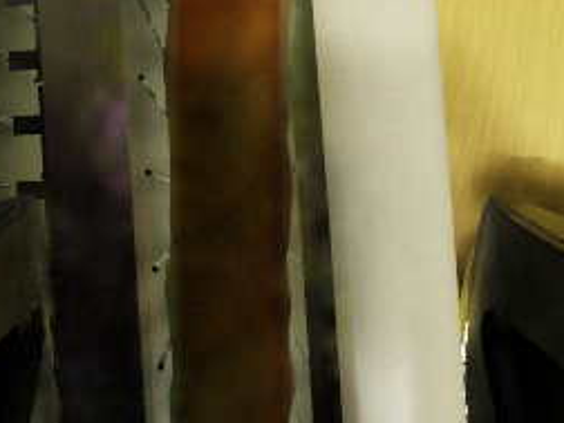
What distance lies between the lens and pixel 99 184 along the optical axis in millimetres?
136

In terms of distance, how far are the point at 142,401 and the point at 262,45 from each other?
0.221 ft

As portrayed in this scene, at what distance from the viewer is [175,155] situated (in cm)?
10.4

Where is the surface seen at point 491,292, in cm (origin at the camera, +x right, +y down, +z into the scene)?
(1.9, 0.7, 7.6)

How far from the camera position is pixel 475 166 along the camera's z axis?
1.007 ft

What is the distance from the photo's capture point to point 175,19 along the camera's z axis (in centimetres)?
10.4

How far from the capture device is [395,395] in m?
0.14

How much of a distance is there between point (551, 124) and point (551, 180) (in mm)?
21

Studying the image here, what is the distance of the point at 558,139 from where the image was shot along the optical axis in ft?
1.01

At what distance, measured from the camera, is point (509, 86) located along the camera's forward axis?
307 millimetres

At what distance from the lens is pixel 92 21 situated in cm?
13.6

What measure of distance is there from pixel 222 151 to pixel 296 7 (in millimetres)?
45

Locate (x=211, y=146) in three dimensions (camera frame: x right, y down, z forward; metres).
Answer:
(-0.009, -0.009, 0.104)

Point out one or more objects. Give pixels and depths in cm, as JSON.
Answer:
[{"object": "toast slice", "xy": [233, 70], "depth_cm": 10.4}]

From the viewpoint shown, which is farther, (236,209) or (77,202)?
(77,202)
